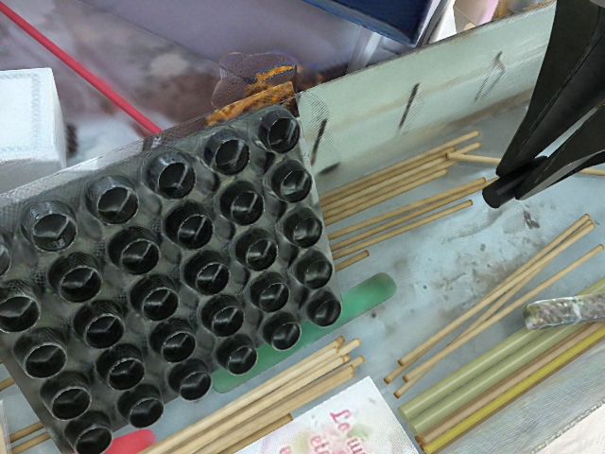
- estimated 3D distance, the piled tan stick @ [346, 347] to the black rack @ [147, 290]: 9.6 cm
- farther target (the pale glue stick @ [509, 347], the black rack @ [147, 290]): the pale glue stick
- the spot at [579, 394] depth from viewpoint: 23.6 cm
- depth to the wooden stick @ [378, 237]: 32.3 cm
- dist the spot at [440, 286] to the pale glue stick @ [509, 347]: 4.3 cm
